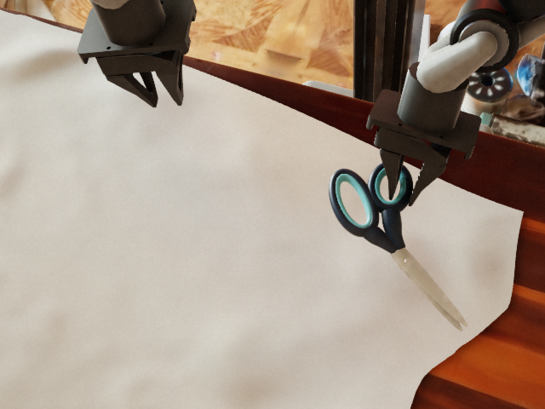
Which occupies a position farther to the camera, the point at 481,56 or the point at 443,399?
the point at 443,399

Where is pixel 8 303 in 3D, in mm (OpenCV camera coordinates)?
(-316, 119, 905)

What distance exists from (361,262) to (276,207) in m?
0.127

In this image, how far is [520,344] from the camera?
32.66 inches

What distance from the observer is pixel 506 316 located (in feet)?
2.772

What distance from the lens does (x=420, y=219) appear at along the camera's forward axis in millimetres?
902

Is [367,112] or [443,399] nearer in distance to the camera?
[443,399]

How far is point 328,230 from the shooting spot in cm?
90.9

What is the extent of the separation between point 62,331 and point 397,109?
0.466m

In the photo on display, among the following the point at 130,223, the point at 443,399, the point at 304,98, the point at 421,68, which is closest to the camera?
the point at 421,68

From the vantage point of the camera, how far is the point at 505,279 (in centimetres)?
86.1

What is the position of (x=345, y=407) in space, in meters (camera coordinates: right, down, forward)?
(0.079, 0.221, 0.815)

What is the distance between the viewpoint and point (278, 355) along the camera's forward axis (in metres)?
0.844

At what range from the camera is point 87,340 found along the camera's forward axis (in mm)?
877

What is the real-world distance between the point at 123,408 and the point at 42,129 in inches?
15.68

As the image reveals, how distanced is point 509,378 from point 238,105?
0.480m

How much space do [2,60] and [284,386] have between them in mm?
608

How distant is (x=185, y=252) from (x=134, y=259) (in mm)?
63

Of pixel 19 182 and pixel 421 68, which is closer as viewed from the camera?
pixel 421 68

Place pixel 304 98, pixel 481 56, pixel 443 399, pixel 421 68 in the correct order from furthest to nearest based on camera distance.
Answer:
pixel 304 98 > pixel 443 399 > pixel 421 68 > pixel 481 56

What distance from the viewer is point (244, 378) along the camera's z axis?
2.736 ft

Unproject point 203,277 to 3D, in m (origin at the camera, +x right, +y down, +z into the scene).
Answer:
(-0.083, 0.087, 0.898)

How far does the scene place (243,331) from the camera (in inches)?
33.83
